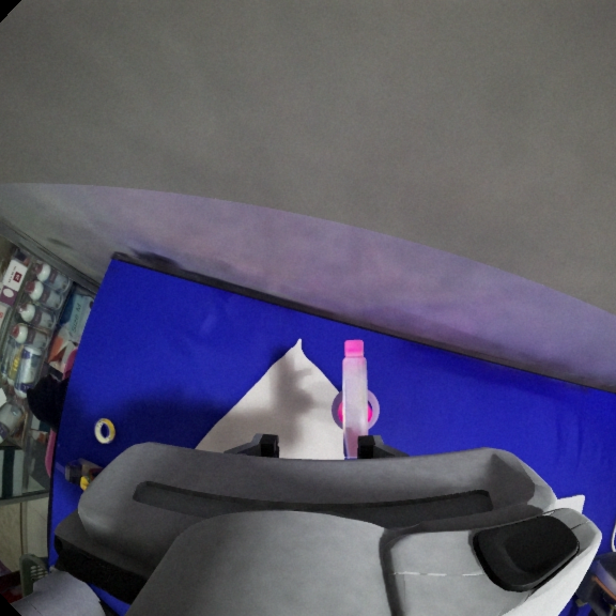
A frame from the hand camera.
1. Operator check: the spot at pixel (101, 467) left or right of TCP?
Left
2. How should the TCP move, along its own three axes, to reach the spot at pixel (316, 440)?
0.012 m left, then 0.088 m down, then 0.188 m forward
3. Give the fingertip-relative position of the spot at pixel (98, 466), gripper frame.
0.377 m left, then 0.176 m down, then 0.157 m forward
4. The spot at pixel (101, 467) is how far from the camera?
0.345 m
